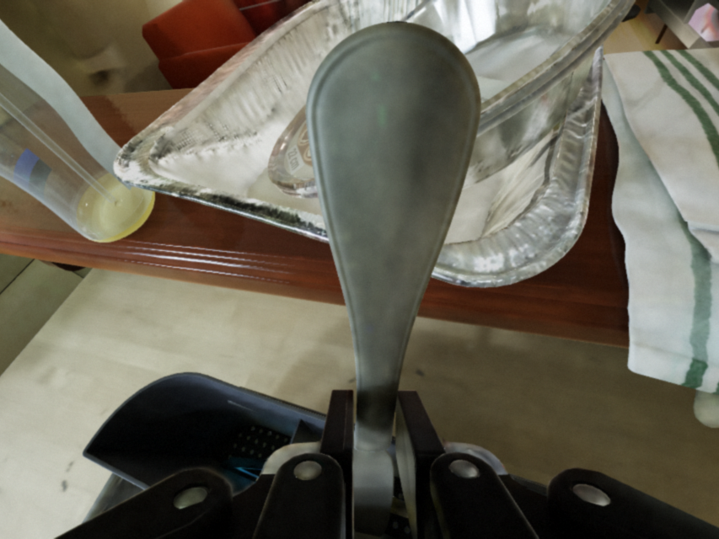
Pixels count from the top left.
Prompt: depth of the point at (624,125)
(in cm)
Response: About 21.3cm from the camera.

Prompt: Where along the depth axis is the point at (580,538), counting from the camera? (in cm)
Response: That's 4.5cm.

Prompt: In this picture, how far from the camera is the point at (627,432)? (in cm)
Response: The camera is 24.9cm from the point at (627,432).

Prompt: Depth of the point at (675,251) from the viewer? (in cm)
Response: 15.5cm from the camera.

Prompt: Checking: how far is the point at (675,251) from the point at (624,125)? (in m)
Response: I'd say 0.111m.

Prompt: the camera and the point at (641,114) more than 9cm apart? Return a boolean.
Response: true

